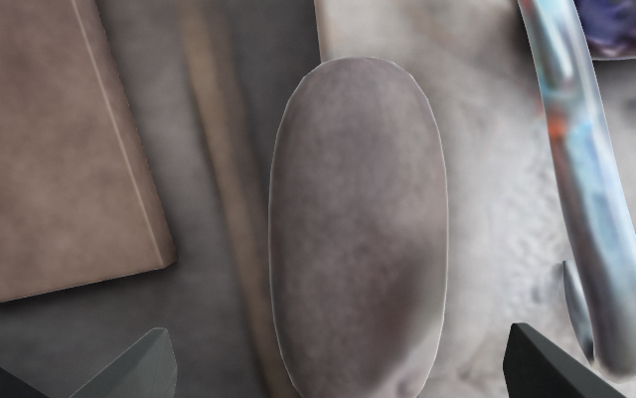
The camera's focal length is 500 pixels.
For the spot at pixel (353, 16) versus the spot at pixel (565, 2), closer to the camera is the spot at pixel (565, 2).
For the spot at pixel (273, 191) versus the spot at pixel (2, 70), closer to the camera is the spot at pixel (273, 191).
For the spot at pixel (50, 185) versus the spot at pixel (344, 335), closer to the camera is the spot at pixel (344, 335).
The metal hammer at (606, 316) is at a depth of 12.9 centimetres.
